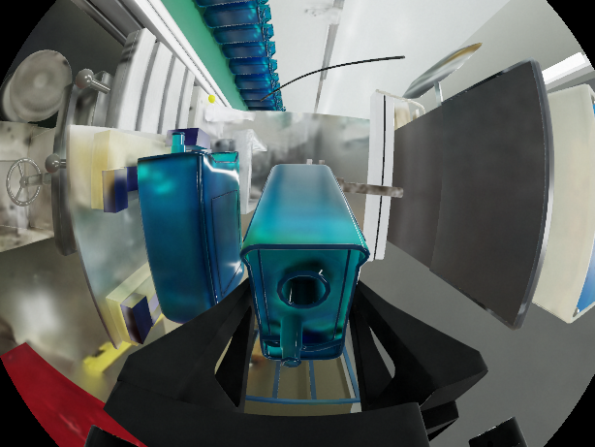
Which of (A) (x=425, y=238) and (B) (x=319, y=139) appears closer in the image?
(A) (x=425, y=238)

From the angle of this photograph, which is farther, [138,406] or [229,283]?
[229,283]

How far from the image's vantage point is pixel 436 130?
245 mm

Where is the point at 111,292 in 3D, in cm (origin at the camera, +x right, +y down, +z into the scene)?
(-12.6, 4.7, 11.3)

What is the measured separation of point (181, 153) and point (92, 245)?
0.081 meters

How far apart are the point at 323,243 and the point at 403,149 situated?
35.2cm

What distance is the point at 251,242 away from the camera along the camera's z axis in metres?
0.077

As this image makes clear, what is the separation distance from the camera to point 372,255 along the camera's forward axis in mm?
367

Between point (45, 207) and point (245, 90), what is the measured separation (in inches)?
28.78

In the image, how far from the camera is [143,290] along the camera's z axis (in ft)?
0.436

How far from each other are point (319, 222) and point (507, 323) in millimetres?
177

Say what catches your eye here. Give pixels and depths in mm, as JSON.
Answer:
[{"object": "teal plastic container", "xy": [301, 218], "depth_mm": 93}]

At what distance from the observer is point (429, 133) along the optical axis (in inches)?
10.33

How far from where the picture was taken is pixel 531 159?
99 millimetres

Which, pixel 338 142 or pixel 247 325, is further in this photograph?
pixel 338 142

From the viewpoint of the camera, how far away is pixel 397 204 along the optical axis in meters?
0.377

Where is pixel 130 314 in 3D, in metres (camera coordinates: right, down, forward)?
(-0.103, 0.056, 0.106)

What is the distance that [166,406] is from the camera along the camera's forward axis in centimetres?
3.1
